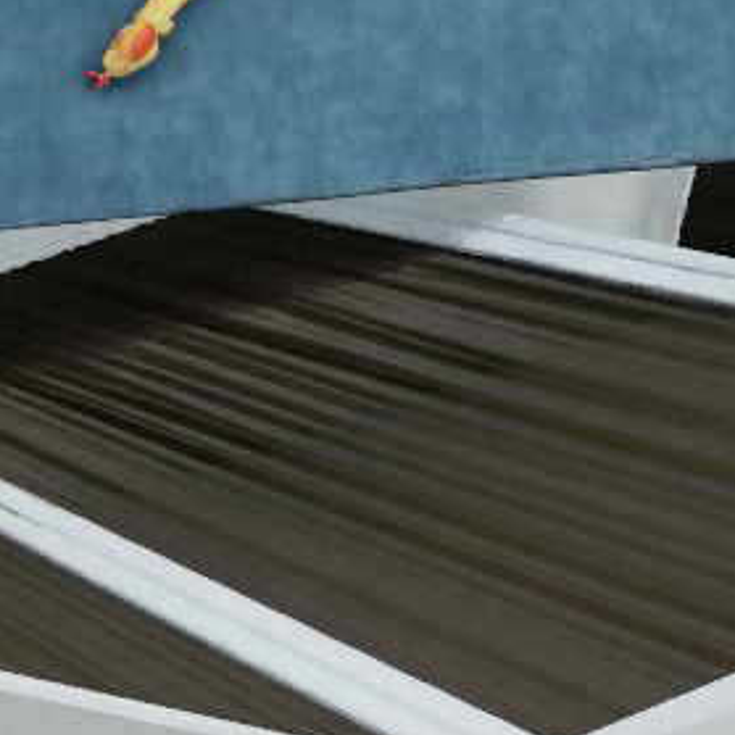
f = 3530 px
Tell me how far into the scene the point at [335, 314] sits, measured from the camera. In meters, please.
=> It's about 2.68 meters away.
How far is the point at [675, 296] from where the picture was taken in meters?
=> Its depth is about 2.45 meters.
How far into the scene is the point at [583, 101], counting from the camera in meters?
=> It's 2.73 meters away.
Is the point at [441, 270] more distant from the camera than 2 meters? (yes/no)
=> yes
